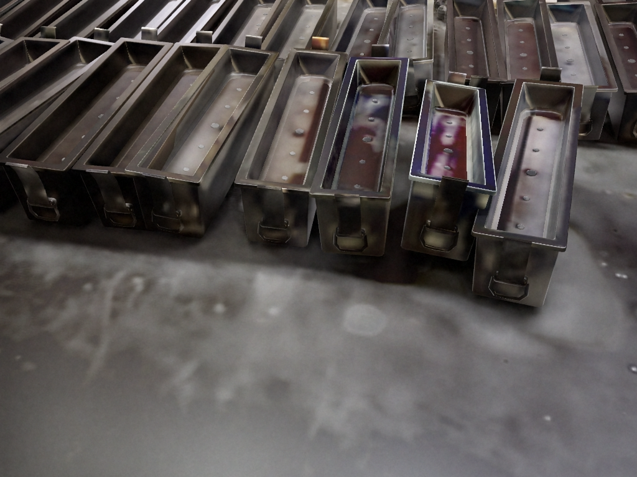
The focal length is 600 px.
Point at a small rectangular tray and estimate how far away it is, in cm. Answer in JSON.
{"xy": [443, 151], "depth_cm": 28.0}
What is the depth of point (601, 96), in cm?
32.8
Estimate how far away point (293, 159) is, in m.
0.278
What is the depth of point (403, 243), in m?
0.241
